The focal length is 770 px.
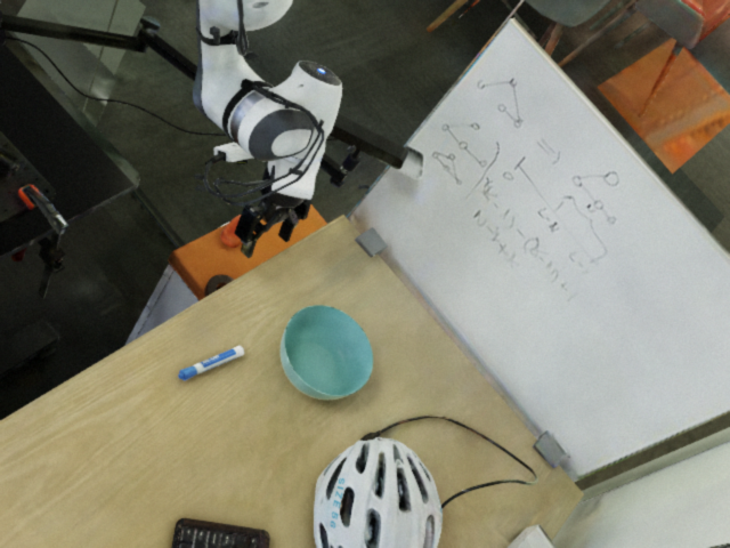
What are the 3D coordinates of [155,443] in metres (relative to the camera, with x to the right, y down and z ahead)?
(-0.317, 0.257, 1.172)

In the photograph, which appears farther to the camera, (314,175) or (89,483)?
(314,175)

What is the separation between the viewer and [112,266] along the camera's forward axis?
2.167 metres

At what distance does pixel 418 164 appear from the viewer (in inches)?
58.06

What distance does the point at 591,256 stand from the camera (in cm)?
132.8

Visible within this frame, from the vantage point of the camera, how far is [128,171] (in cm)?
135.6

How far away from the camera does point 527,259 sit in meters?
1.413

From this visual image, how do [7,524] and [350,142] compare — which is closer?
[7,524]

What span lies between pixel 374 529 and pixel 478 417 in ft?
1.319

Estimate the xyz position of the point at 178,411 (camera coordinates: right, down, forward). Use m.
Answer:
(-0.293, 0.216, 1.215)

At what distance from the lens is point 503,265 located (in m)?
1.453

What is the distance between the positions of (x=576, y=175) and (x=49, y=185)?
863mm

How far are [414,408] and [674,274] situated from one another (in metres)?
0.512

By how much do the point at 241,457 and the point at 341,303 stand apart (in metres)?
0.376

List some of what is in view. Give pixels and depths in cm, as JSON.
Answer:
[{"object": "blue marker", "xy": [221, 357], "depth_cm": 127.8}, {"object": "teal bowl", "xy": [322, 340], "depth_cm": 140.5}, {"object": "black cable", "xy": [373, 435], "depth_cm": 134.6}]

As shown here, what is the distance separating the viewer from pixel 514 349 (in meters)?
1.526

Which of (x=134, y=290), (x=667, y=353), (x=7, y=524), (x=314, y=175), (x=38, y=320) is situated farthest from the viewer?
(x=134, y=290)

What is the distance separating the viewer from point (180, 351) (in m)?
1.269
